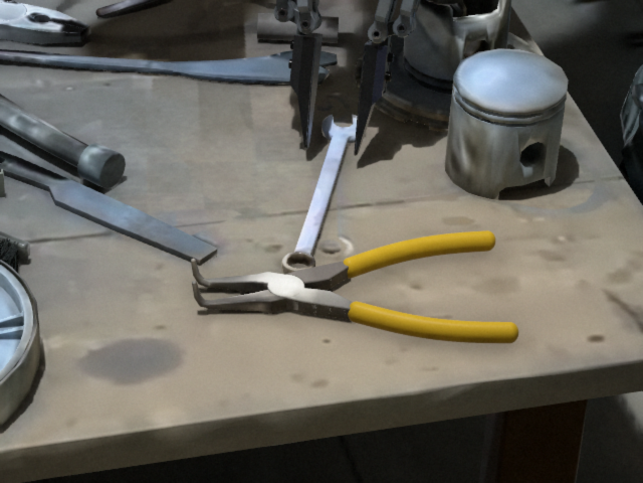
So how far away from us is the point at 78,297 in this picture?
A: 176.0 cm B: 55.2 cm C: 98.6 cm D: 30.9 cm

C

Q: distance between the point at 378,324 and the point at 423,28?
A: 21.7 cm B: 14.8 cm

A

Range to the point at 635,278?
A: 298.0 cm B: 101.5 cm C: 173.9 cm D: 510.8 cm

B

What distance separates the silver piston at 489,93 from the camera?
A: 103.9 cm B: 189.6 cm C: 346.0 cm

A

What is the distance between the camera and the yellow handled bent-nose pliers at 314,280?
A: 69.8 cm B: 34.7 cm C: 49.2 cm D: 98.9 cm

D

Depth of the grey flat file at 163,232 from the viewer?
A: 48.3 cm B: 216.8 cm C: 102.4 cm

C

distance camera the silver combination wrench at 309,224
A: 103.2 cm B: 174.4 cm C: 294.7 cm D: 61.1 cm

A

